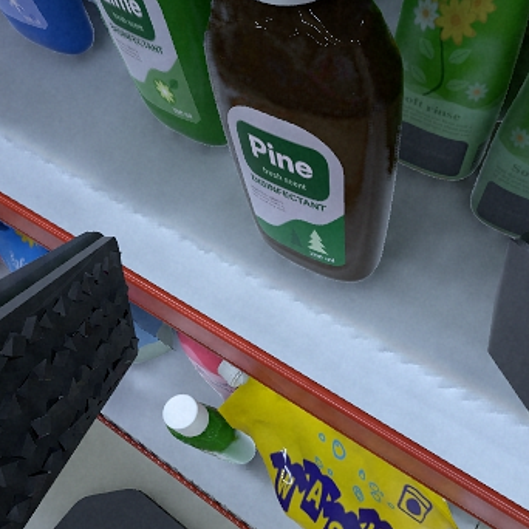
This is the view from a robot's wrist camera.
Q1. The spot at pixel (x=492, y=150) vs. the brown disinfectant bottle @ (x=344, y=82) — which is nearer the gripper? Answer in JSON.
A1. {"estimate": "brown disinfectant bottle @ (x=344, y=82)"}

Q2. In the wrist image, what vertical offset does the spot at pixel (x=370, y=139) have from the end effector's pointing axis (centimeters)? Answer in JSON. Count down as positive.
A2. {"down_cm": -2.2}

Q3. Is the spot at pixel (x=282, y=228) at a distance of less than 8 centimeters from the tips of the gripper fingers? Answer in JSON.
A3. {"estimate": false}

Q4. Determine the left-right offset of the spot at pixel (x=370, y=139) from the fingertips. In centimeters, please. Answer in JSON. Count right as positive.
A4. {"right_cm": 1.9}

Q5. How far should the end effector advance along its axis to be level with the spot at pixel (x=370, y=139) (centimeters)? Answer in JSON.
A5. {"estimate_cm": 7.7}

